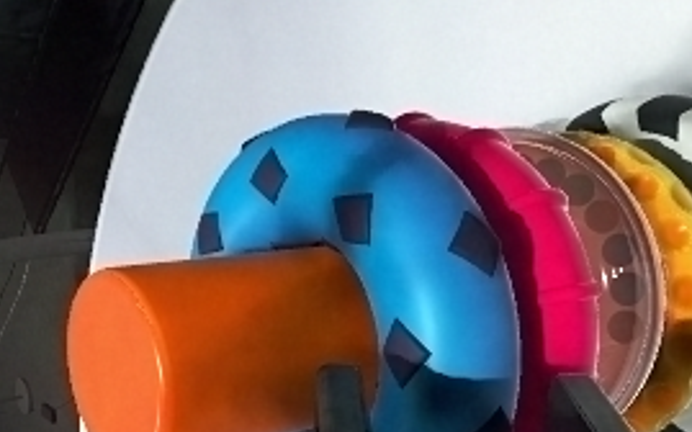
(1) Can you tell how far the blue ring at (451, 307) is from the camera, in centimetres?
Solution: 17.0 centimetres or so.
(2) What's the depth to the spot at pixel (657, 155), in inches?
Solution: 10.8 inches or so.
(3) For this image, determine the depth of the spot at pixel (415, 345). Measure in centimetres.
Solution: 17.1 centimetres, roughly.
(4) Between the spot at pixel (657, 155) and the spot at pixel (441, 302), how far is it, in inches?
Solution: Approximately 5.1 inches.
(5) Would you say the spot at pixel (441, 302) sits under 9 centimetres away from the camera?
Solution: No.
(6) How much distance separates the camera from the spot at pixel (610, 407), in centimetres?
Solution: Looks like 15.2 centimetres.
